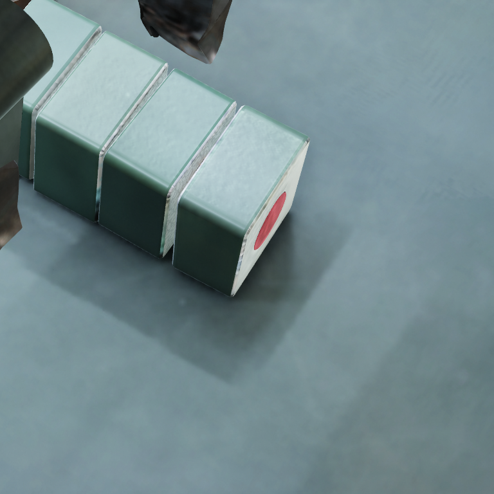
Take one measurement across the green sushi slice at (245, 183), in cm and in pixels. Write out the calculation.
Physical size: about 5.1 cm
Edge pixels: (187, 274), (284, 124)
Size in the image = sqrt((284 - 187)^2 + (274 - 124)^2) = 179 px
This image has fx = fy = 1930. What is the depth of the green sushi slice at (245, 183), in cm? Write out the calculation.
Distance from the camera = focal length * physical size / size in the image = 1930 * 5.1 / 179 = 55.0 cm
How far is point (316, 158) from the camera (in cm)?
57.3
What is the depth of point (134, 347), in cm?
53.7
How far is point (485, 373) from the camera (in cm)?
54.0
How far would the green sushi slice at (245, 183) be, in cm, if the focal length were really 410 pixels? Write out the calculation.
Distance from the camera = focal length * physical size / size in the image = 410 * 5.1 / 179 = 11.7 cm
